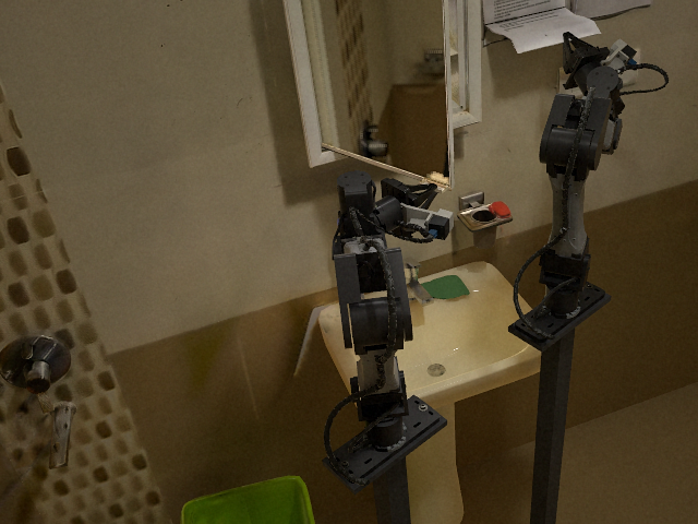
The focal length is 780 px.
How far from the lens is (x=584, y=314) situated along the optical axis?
5.005 ft

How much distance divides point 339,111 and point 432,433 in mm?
629

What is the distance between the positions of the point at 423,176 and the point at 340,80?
23.7cm

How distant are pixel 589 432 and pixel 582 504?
0.932 ft

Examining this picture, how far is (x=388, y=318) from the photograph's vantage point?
97.9 centimetres

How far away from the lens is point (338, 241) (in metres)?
1.281

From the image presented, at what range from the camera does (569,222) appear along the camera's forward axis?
4.540 feet

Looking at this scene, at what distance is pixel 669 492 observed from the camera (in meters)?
2.354

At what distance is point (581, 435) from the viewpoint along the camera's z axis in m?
2.559

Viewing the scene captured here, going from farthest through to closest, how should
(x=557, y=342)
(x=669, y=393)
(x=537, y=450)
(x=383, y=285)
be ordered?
(x=669, y=393), (x=537, y=450), (x=557, y=342), (x=383, y=285)

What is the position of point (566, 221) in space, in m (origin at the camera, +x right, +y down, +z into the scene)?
(0.380, -0.071, 1.371)

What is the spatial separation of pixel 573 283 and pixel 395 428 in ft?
1.519

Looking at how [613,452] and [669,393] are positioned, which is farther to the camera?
[669,393]

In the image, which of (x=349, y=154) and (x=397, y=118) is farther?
(x=349, y=154)

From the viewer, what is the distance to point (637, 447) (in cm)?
249.9

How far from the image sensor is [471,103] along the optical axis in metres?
1.639

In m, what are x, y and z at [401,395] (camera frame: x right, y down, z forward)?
(0.084, 0.212, 1.243)
